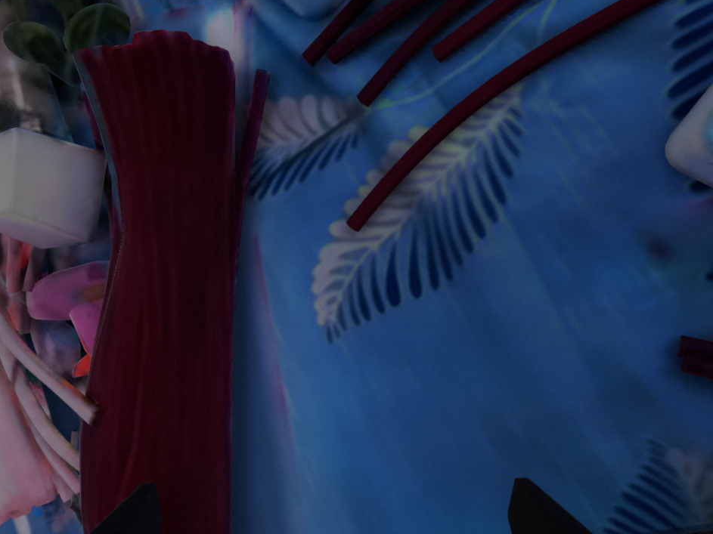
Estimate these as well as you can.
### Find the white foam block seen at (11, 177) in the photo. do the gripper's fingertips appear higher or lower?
lower

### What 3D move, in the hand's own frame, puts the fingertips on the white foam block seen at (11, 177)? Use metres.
left: 0.145m, up: 0.055m, forward: 0.116m

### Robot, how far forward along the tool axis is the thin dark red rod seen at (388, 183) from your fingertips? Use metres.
0.107m

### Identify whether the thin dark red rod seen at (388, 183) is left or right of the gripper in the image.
right

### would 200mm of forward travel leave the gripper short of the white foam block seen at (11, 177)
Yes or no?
no

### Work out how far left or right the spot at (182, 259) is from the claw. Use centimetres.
left: 6.6cm

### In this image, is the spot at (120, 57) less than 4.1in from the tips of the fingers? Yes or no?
no

